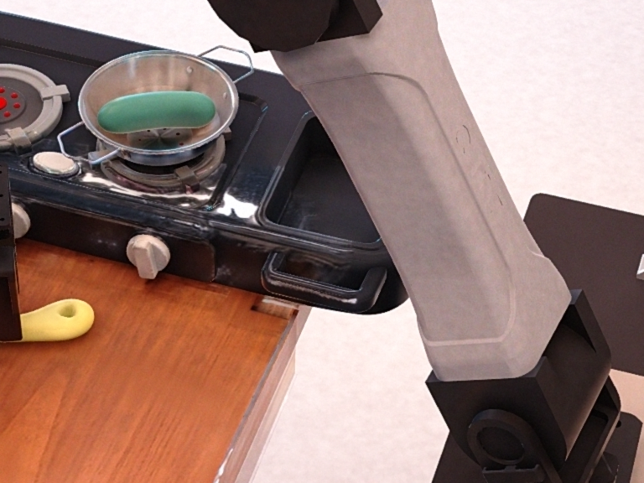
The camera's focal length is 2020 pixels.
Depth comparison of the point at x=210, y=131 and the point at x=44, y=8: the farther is the point at x=44, y=8.
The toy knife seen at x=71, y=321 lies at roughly 1.19 m from the camera.
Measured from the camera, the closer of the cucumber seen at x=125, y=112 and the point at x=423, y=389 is the cucumber seen at x=125, y=112.
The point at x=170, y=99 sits 1.24 m from the camera.
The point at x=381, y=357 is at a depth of 2.18 m.
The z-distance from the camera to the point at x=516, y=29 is 2.61 m.
